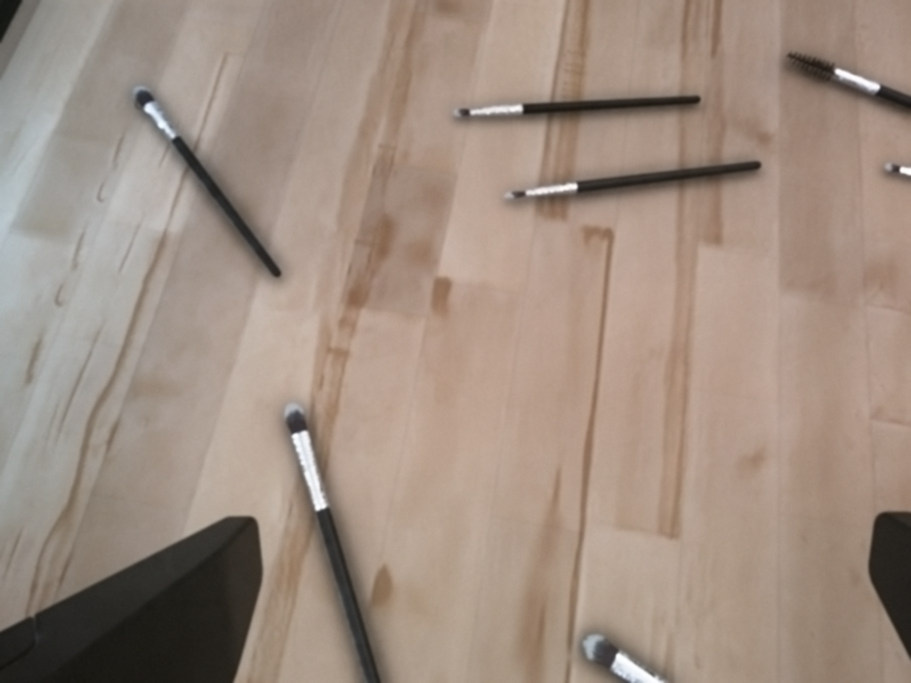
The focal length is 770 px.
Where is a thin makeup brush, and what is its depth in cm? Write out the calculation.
Position in the image: (616, 105)
Edge pixels: (453, 112), (700, 99)
Span in the image = √((700 - 453)² + (112 - 99)²) = 247 px
Physical span ≈ 14.2 cm
Distance from the camera = focal length × physical span / span in the image = 770 × 14.2 / 247 = 44.3 cm
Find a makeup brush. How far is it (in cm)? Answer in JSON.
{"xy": [894, 97], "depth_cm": 44.0}
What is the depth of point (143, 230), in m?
0.403
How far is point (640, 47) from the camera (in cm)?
45.9
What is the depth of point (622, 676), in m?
0.320
